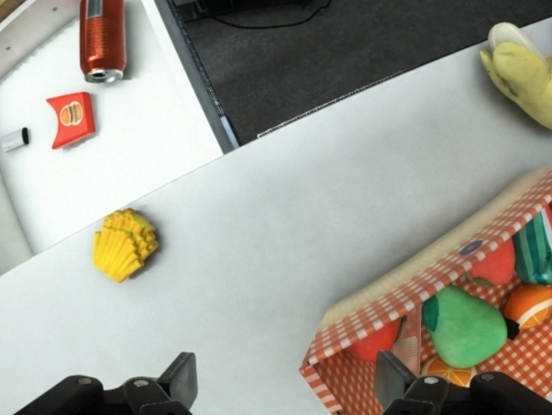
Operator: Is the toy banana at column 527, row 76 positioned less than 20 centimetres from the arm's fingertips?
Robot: no
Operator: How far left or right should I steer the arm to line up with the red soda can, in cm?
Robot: left 22.7
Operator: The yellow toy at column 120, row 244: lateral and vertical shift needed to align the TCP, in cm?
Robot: left 13.3, then up 5.1
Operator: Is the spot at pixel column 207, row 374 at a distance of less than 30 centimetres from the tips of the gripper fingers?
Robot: yes
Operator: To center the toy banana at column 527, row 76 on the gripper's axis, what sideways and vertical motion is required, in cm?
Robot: right 18.9, then up 17.5
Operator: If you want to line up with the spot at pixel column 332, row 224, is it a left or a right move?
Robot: right
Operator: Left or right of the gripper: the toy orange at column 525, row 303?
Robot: right
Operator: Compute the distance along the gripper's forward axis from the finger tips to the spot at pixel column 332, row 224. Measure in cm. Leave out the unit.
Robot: 12.7
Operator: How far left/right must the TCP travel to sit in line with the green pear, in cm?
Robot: right 13.8
